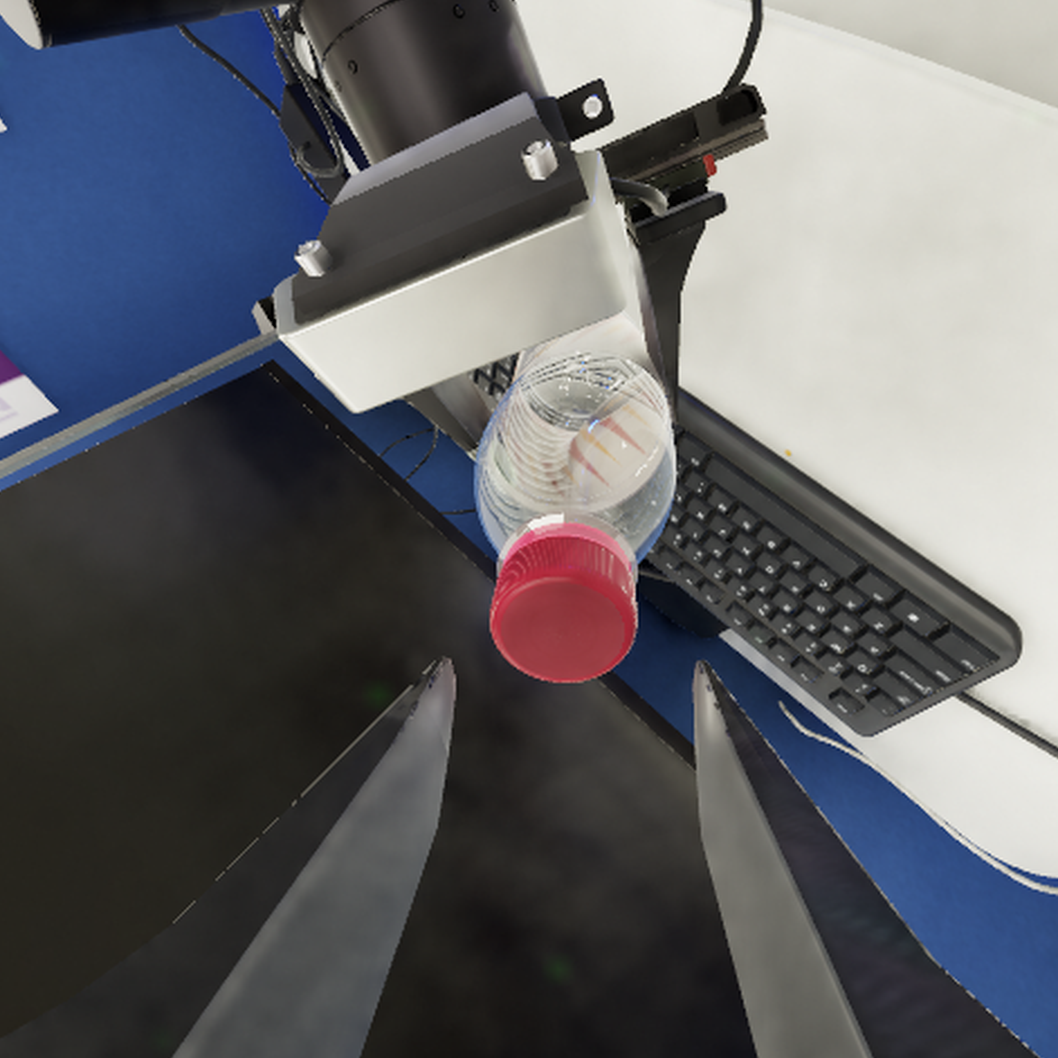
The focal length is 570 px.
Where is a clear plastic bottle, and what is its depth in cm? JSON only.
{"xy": [537, 457], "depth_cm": 14.3}
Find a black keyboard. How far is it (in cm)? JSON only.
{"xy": [818, 614], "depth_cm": 36.6}
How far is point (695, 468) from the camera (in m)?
0.374
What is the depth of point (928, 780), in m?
0.435
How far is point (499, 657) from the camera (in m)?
0.372
